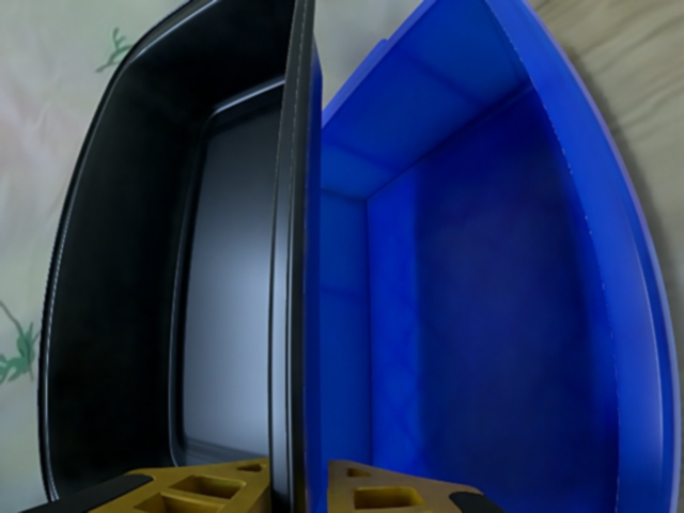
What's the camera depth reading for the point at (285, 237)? around 2.6 inches
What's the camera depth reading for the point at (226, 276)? around 5.4 inches
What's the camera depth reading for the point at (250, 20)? around 5.2 inches
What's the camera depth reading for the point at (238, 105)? around 6.8 inches
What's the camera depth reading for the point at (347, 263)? around 12.1 inches
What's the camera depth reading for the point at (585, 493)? around 4.3 inches
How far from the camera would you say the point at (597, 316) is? around 5.2 inches
